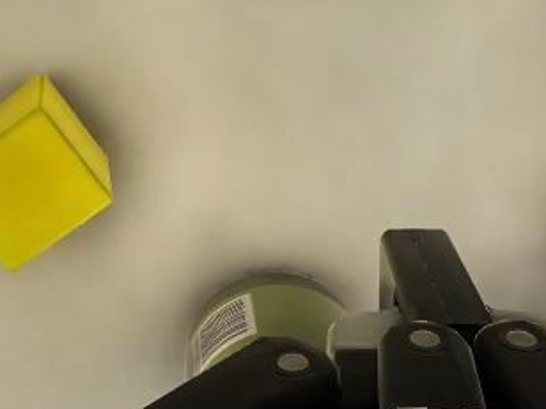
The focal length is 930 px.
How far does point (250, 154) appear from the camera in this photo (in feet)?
0.835

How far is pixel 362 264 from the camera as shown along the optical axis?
0.886 ft

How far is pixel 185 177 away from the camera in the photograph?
0.836 ft

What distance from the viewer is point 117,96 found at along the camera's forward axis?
244 mm

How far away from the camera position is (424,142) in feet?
0.848

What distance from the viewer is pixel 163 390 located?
27.8cm

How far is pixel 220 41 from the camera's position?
242 mm

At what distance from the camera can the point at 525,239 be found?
0.894 feet
